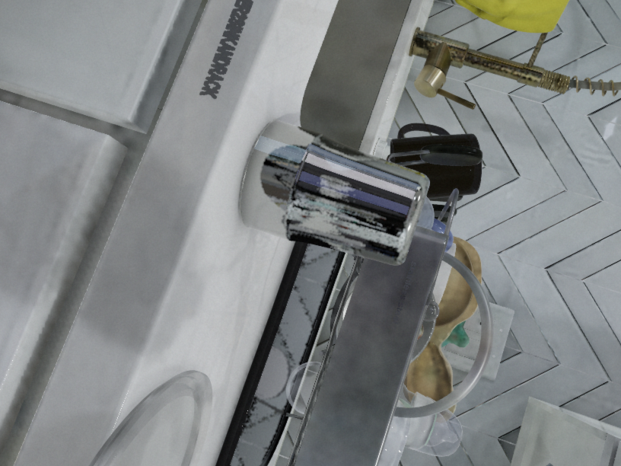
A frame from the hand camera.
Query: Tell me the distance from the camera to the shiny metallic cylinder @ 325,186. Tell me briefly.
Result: Roughly 10.1 inches.
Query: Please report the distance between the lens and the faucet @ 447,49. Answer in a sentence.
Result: It's about 31.0 inches away.
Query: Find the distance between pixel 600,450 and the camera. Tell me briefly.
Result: Depth: 20.6 inches.
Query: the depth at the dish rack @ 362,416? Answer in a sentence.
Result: The depth is 14.9 inches.
